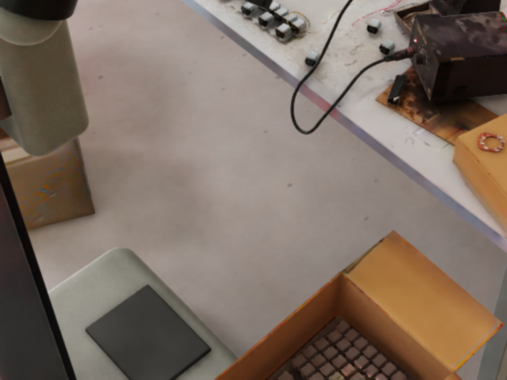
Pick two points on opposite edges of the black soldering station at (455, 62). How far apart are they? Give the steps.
Physical size ≈ 13.1 cm
Opposite edges: (452, 15), (458, 99)
Size in the image = √((458 - 452)² + (99 - 15)²) = 84 px
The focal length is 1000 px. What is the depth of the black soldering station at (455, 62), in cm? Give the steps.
Depth = focal length · physical size / size in the image = 1000 · 13.1 / 84 = 156.0 cm
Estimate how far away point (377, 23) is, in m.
1.62
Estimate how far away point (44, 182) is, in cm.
219.6
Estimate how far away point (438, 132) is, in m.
1.48
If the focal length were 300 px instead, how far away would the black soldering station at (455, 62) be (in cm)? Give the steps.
Depth = focal length · physical size / size in the image = 300 · 13.1 / 84 = 46.8 cm
